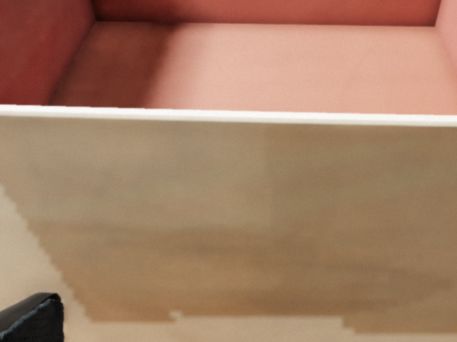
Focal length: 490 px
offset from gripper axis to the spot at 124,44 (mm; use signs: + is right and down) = (-86, -17)
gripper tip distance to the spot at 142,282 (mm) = 30
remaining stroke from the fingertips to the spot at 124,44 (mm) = 174
